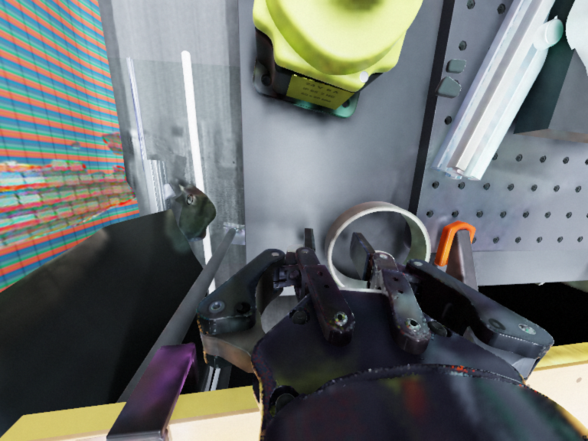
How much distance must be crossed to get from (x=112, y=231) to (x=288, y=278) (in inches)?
28.29

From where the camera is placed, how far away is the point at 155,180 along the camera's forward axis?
2.787ft

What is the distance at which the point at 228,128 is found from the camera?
2.993 ft

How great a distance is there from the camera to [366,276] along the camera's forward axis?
0.138 meters

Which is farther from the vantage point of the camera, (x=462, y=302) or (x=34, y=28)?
(x=34, y=28)

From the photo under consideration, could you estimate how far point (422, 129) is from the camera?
0.171 metres

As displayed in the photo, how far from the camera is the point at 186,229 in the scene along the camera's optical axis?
846 millimetres

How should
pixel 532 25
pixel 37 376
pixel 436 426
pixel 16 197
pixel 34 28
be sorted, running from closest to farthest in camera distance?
pixel 436 426 → pixel 532 25 → pixel 37 376 → pixel 16 197 → pixel 34 28

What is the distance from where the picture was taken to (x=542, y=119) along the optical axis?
0.441 feet

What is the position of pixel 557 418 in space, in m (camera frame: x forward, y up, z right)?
(0.033, -0.032, 0.043)

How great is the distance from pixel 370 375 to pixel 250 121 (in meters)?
0.163

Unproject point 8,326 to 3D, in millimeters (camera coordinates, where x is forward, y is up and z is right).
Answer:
(287, -151, -406)

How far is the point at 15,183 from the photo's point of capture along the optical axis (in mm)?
441

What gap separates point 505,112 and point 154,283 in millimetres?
797

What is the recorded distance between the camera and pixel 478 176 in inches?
5.84

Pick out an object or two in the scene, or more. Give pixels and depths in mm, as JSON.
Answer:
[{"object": "tape roll", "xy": [421, 243], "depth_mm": 165}]

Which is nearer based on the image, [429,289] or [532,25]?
[429,289]

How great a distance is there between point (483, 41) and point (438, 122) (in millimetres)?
63
